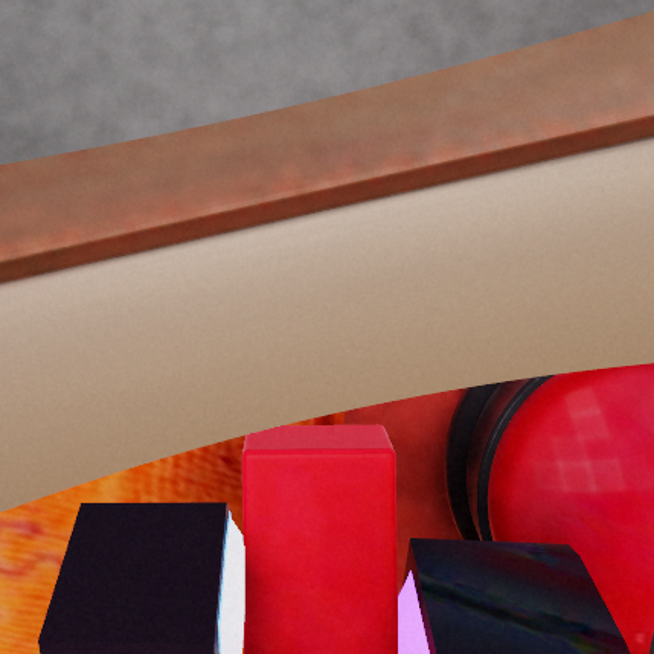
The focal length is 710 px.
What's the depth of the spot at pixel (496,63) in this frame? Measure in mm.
18
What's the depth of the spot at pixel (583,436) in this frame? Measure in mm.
172
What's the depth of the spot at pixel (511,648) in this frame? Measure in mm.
114
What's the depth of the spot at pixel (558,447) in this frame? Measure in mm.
173
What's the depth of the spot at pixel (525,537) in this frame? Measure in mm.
178
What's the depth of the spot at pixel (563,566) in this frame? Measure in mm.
128
